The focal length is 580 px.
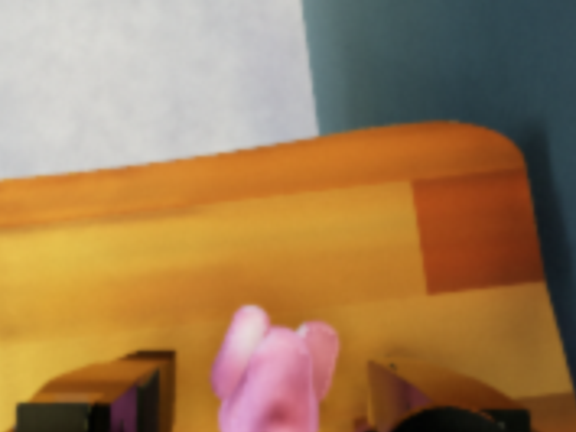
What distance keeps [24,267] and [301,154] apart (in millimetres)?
83

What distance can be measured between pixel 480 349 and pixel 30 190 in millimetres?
132

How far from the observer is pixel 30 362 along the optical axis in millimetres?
157

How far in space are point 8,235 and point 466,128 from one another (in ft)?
0.436

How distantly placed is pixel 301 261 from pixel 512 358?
0.063 m

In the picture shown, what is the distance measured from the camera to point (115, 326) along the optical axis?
15.8cm

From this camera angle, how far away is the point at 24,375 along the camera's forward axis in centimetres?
15.7

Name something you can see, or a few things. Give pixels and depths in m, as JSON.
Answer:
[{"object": "pink plush toy", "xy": [271, 401], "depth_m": 0.139}]

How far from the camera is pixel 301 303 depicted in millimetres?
161

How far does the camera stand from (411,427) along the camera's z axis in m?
0.095

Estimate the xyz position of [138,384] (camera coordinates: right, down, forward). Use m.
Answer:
(-0.030, 0.033, 0.115)

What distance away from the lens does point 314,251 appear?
162 millimetres

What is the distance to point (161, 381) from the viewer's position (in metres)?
0.136

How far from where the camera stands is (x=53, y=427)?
3.81 inches

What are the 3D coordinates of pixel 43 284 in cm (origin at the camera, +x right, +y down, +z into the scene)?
(-6.8, 1.9, 15.8)
